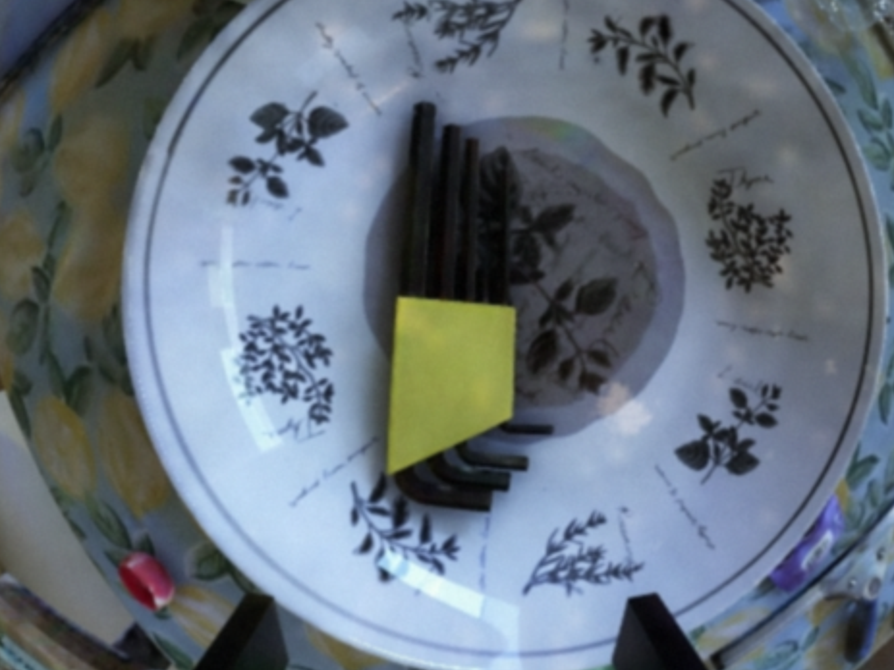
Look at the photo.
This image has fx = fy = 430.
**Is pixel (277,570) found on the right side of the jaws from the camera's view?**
nope

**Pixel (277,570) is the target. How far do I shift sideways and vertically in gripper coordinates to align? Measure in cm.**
7.2 centimetres left; 3.7 centimetres down

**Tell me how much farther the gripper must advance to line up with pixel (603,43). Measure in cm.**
roughly 9.4 centimetres

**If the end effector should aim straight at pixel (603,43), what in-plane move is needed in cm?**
7.2 centimetres right; 19.6 centimetres up

